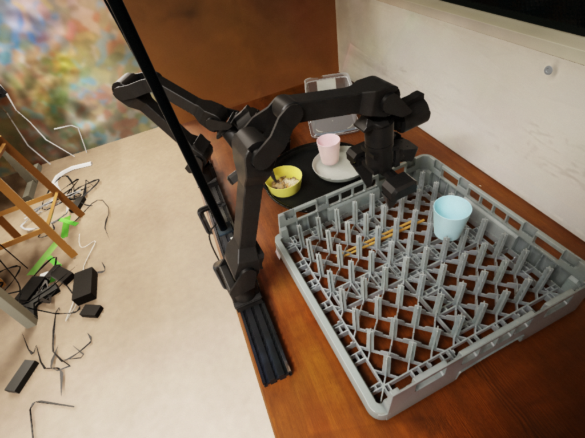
the pink cup located at column 331, row 141 depth estimate:
114.7 centimetres
est. distance the grey dishwasher rack located at column 570, row 291 to the blue cup located at column 447, row 222:
23.7 centimetres
viewer distance to the yellow bowl located at column 283, row 171:
112.1 centimetres
depth order pixel column 179, row 259 vs the blue cup located at column 447, row 222 - farther:
pixel column 179, row 259
the pink cup located at column 331, row 141 / the yellow bowl located at column 283, row 171 distance:
19.3 centimetres
